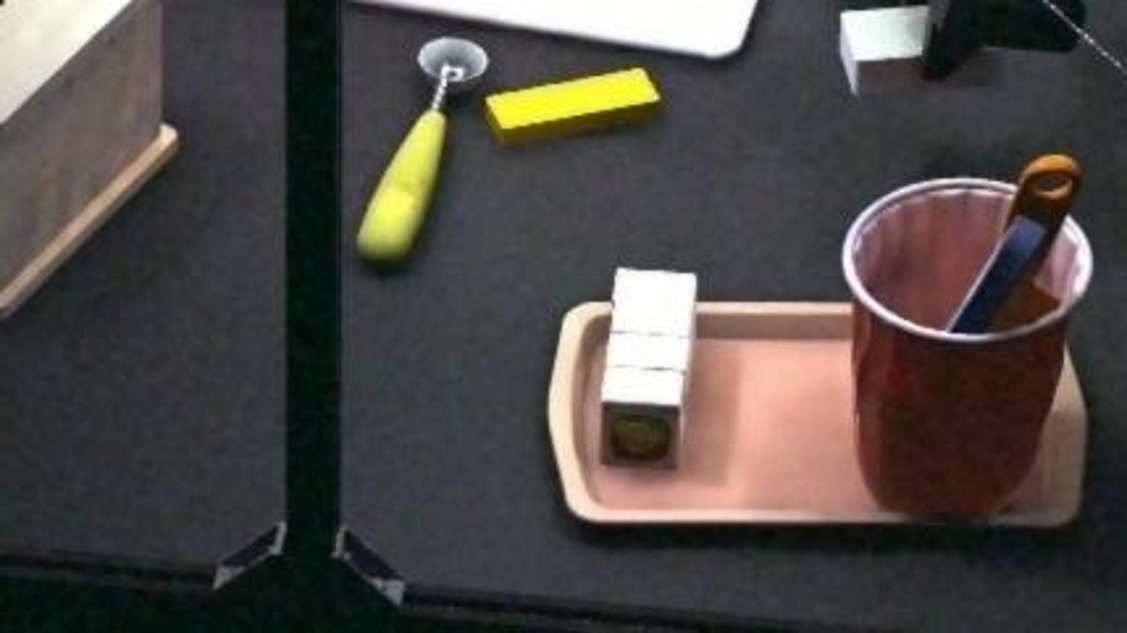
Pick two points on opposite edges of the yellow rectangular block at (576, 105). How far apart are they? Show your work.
Real span ≈ 7.6 cm
Edges: (488, 122), (653, 91)
Span in the image = √((653 - 488)² + (122 - 91)²) = 168 px
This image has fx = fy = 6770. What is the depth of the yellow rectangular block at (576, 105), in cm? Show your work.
Distance from the camera = focal length · real span / span in the image = 6770 · 7.6 / 168 = 306.3 cm
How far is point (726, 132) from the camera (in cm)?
305.0
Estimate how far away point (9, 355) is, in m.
2.903
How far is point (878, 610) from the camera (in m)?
2.803
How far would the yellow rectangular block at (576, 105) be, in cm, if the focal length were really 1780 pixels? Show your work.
Distance from the camera = focal length · real span / span in the image = 1780 · 7.6 / 168 = 80.5 cm
